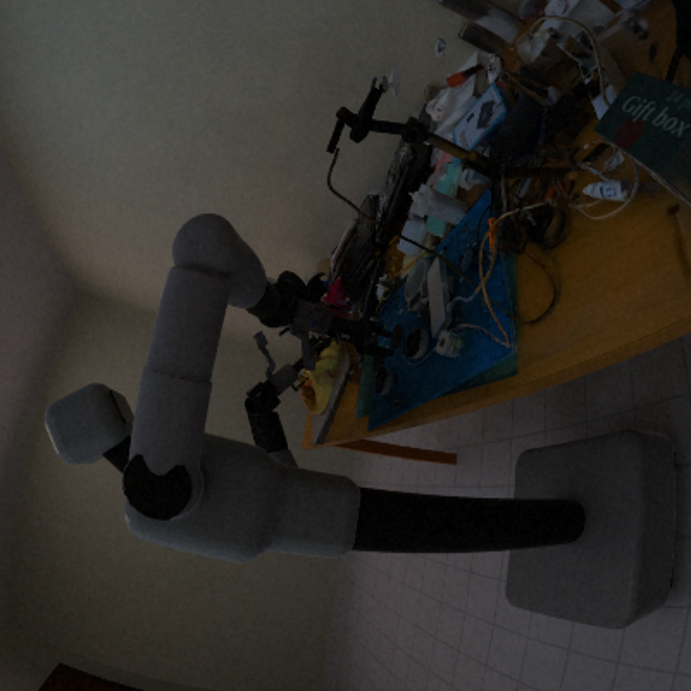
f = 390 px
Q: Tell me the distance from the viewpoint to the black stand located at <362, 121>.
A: 0.437 m from the camera.
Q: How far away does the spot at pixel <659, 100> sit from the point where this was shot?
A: That's 0.186 m.
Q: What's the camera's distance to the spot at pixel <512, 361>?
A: Close to 0.500 m.
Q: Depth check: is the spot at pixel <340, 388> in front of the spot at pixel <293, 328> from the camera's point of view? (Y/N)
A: N
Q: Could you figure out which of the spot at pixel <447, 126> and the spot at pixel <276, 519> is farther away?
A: I think the spot at pixel <447, 126>.
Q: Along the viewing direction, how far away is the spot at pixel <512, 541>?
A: 0.727 m or so.
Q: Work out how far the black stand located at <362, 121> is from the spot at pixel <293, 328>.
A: Around 0.465 m.
